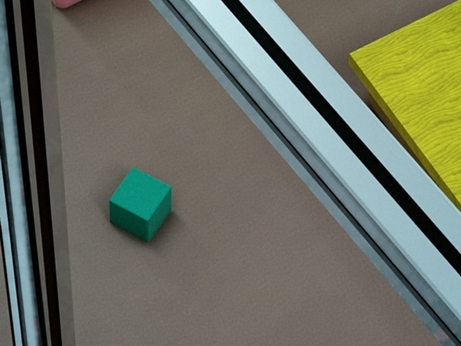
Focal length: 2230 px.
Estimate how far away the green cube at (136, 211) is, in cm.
252.7
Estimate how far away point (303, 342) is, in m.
2.379
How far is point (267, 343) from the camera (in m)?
2.376
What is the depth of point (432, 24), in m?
2.499
